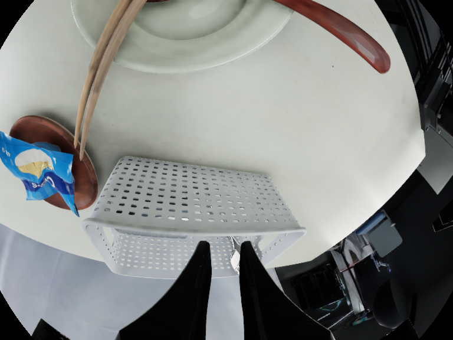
need to line up on the reddish-brown utensil near [383, 62], how much each way
Give it in cm. Round it.
=> right by 9; up by 12
Which way in the onboard image, up or down, gets the tool pointing at the surface at [376, 121]?
=> up
How far apart sideways are the gripper tips and the surface at [115, 72], and in what direction? Give it in cm. Round it.
=> left by 9
Using the camera on the wrist, should the hand be nudged up or down to point right at the surface at [306, 134]?
=> up
How distant is the white basket near [238, 198] from the gripper fingertips? Give it in cm. Round it.
=> 8
Relative to the hand, does the surface at [306, 134] fall on the left or right?
=> right
